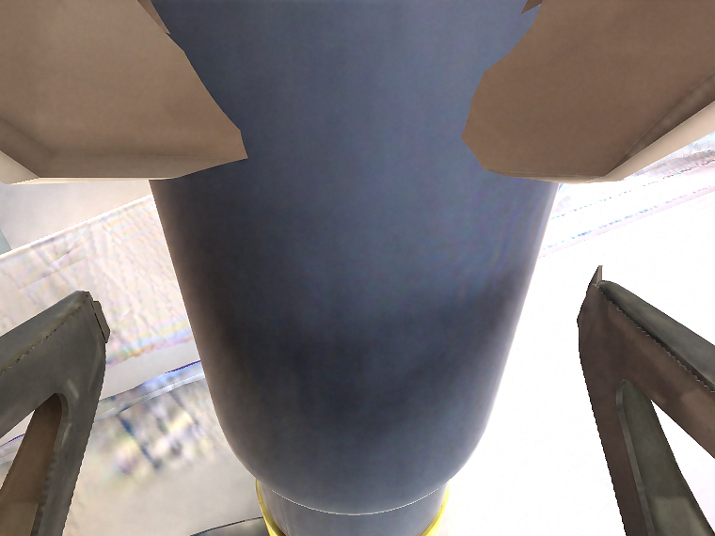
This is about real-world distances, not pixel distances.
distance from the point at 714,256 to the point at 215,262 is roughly 17in
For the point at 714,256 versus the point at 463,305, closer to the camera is the point at 463,305.
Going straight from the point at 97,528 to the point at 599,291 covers 10in.
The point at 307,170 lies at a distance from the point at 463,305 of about 2in.
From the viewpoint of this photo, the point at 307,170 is 3in away.
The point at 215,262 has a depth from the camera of 4in.
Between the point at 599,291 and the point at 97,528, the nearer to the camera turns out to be the point at 599,291.
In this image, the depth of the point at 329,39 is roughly 3in.
